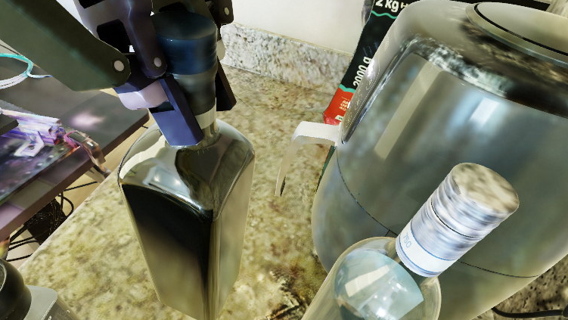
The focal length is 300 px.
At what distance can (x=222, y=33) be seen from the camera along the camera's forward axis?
0.723 meters

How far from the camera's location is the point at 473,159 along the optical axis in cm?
22.1

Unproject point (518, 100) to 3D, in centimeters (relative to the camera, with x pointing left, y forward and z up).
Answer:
(-15.1, 19.6, 3.8)

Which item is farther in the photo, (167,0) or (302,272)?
(302,272)

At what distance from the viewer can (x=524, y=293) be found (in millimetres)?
380

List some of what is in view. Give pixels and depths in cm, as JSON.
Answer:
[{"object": "air fryer", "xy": [333, 234], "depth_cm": 34.6}, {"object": "olive oil bottle", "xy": [182, 244], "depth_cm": 21.3}]

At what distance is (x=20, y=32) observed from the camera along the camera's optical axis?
0.327 ft

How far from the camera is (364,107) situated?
292 mm

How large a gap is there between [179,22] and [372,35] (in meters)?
0.450

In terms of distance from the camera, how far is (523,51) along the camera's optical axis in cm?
21.5

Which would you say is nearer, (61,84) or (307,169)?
(307,169)

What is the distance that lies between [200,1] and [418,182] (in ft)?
0.672

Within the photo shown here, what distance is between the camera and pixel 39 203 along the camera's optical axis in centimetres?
56.2

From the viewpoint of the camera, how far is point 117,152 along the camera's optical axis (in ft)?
5.617

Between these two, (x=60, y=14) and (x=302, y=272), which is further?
(x=302, y=272)

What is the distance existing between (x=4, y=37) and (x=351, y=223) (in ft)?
0.948

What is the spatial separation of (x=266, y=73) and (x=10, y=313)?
0.660 m

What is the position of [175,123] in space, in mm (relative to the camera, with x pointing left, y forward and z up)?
(55, 154, 18)
